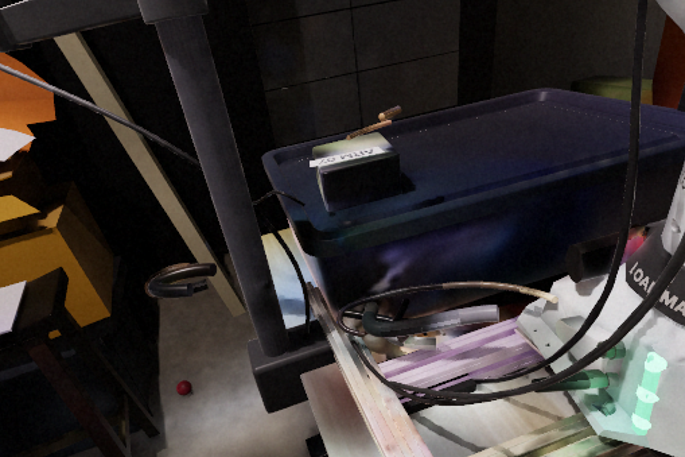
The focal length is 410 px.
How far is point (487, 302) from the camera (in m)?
0.555
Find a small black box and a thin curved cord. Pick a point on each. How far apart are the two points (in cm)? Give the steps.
Small black box: at (351, 171), depth ≈ 48.9 cm
Thin curved cord: at (451, 285), depth ≈ 45.8 cm
Offset in the image plane ≈ 17.4 cm
Depth offset = 48.9 − 45.8 = 3.1 cm
Total distance = √(offset in the image plane² + depth offset²) = √(17.4² + 3.1²) = 17.7 cm
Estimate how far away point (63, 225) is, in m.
1.124
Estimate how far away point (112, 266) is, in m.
1.481
